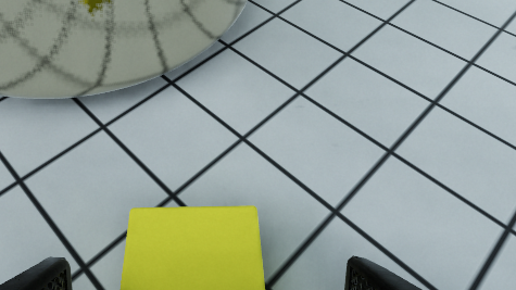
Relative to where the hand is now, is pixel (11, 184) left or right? left
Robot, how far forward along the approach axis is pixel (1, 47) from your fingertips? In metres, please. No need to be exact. 0.05
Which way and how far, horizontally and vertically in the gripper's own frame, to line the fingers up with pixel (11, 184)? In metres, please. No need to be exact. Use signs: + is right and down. -0.08, -0.01
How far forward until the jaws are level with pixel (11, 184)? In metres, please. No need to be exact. 0.05
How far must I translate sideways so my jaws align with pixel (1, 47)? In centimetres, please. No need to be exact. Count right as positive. -8
